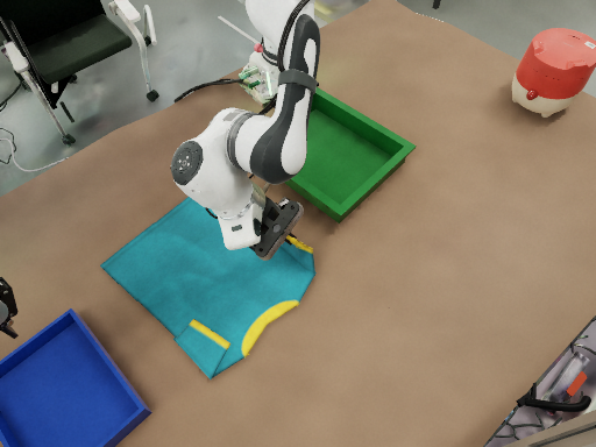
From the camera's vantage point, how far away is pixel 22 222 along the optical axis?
112.1cm

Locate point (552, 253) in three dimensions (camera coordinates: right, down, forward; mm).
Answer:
(591, 69, 1018)

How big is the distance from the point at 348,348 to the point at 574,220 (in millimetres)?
645

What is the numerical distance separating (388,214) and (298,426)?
0.533 meters

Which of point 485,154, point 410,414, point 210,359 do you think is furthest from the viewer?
point 485,154

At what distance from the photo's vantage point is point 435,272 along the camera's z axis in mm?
1001

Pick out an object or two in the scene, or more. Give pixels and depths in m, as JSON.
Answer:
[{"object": "silver rectangular block", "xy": [575, 369], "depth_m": 0.861}, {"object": "empty chair", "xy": [42, 56], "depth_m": 1.933}]

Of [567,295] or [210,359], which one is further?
[567,295]

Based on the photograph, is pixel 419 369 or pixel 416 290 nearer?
pixel 419 369

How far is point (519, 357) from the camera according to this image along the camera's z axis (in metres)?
0.889

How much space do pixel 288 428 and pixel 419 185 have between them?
26.31 inches

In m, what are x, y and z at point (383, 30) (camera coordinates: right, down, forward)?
(0.296, -0.667, 1.518)

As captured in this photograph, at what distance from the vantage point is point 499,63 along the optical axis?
140.0 cm

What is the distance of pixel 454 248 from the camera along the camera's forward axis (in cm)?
103.4

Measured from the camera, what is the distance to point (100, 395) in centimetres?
87.4

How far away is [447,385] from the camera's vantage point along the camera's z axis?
0.864m

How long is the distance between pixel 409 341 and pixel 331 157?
53.1 centimetres

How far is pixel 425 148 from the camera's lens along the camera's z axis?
1.211 metres
